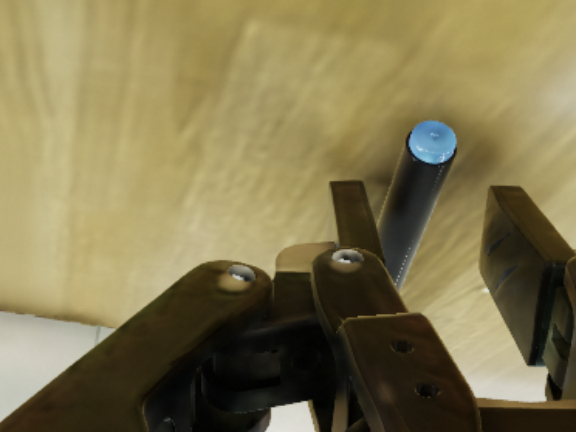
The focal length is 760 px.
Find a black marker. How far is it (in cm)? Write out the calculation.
Pixel: (435, 155)
Edges: (387, 193), (431, 212)
Span in pixels = sqrt((431 - 387)**2 + (212 - 193)**2) = 48 px
Actual span ~ 1.0 cm
Distance = focal length * actual span / span in pixels = 760 * 1.0 / 48 = 15.8 cm
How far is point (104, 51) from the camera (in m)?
0.137
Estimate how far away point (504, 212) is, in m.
0.152
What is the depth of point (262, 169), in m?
0.168
